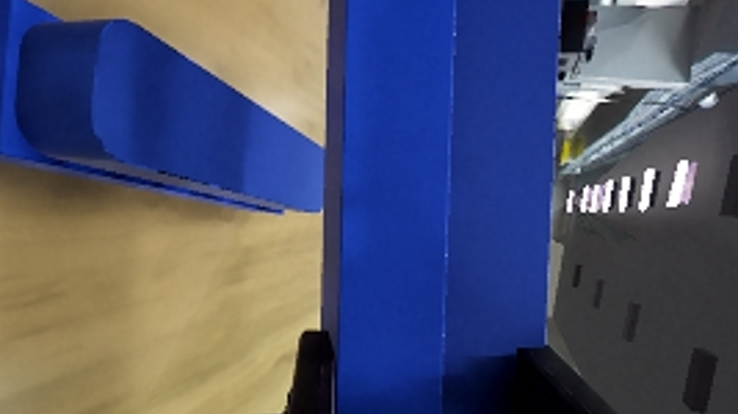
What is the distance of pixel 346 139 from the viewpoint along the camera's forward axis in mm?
77

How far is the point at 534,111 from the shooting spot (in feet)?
0.284

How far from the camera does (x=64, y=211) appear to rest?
0.391 feet

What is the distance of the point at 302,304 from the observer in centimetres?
28.5

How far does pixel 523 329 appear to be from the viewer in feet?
0.270

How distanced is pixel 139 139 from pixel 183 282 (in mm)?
91

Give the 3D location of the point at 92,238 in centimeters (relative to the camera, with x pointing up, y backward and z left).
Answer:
(-1.0, -12.8, 8.3)

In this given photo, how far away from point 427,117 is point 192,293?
135 millimetres

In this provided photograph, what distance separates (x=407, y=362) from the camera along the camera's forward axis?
0.076m

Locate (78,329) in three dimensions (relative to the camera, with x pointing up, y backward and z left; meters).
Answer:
(-0.037, -0.124, 0.087)

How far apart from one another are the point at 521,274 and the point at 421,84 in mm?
38

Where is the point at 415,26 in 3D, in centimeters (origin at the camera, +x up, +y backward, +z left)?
(3.0, -8.1, -0.7)

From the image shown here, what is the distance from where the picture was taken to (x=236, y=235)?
20.4cm

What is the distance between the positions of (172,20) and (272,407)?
207 millimetres

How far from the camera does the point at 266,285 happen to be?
236 millimetres

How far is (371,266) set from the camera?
2.99 inches

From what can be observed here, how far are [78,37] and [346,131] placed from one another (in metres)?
0.055
